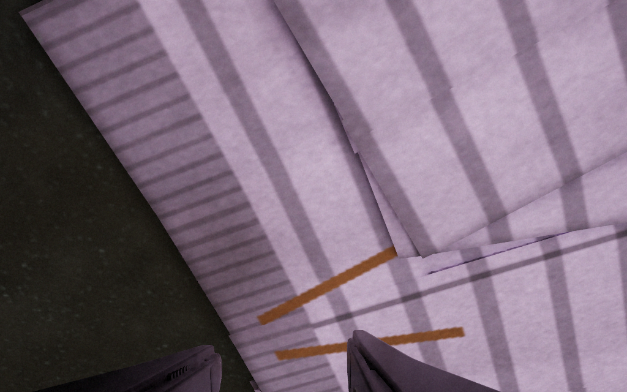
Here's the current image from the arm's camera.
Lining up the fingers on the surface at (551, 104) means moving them 3.0 inches right and 2.1 inches up.
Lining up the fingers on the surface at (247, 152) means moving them 0.6 inches left and 1.5 inches up.
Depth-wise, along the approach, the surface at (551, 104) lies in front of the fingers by 1.8 inches.
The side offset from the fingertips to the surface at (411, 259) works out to 1.6 inches right.
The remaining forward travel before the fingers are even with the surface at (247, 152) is 2.2 inches.
